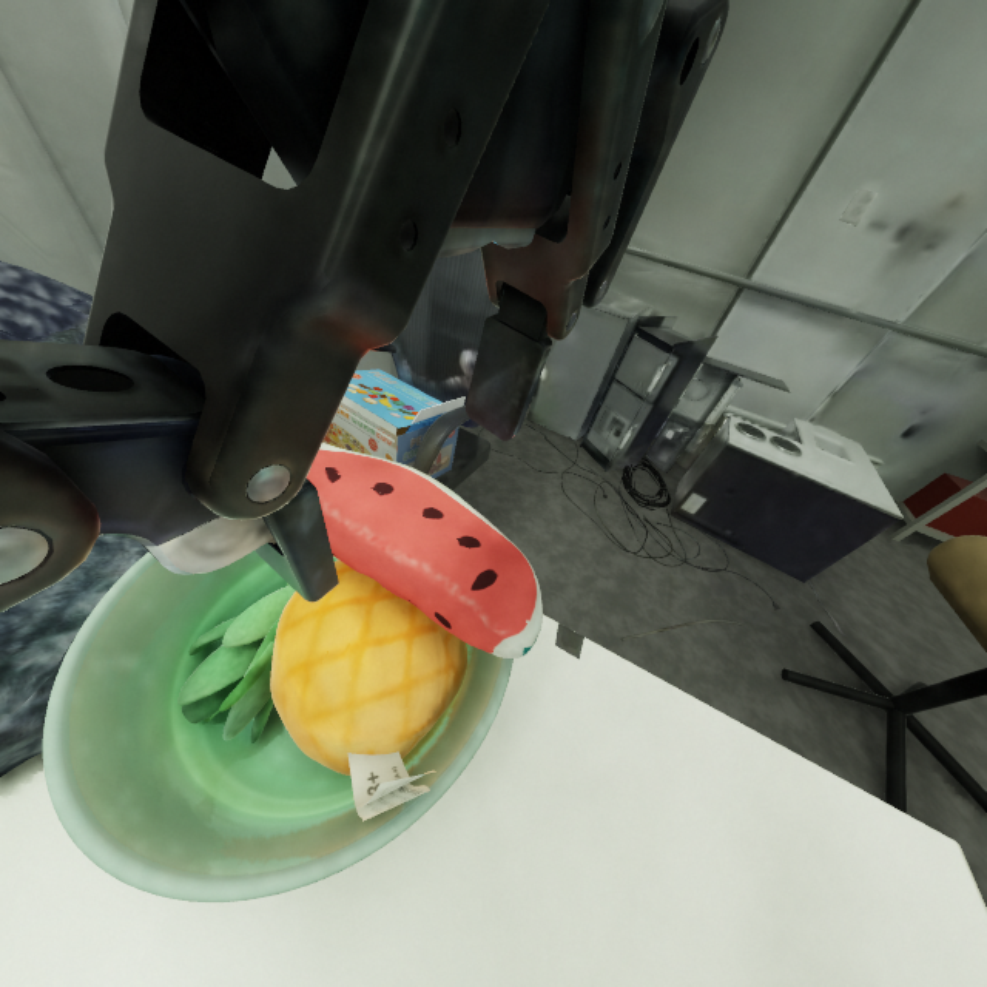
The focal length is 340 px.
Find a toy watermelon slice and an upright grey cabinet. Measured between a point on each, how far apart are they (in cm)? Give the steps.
Toy watermelon slice: at (464, 574), depth ≈ 12.5 cm
Upright grey cabinet: at (634, 404), depth ≈ 153.6 cm
Offset in the image plane ≈ 78.6 cm
Depth offset = 153.6 - 12.5 = 141.1 cm
Distance = √(offset in the image plane² + depth offset²) = √(78.6² + 141.1²) = 161.5 cm
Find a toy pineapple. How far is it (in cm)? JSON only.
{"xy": [326, 683], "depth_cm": 12.8}
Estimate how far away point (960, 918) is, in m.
0.180
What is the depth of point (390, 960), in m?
0.136
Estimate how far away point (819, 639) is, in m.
1.265
